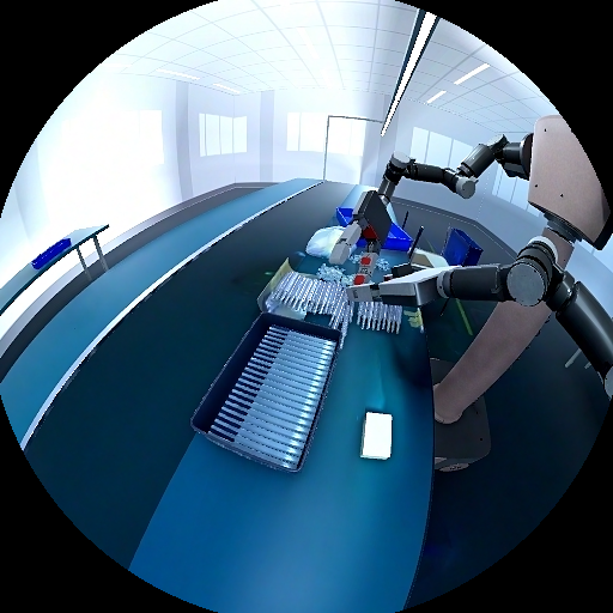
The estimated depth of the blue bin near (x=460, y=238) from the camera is 132.8 cm.
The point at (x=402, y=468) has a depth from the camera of 25.9 cm.
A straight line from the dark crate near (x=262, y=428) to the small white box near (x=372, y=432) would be 17.1 cm long.
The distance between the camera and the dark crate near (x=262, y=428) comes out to 27.5 cm.
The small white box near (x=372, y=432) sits 29.8 cm from the camera.
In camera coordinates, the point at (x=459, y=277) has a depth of 26.5 cm.
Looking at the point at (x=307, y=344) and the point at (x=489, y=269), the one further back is the point at (x=307, y=344).
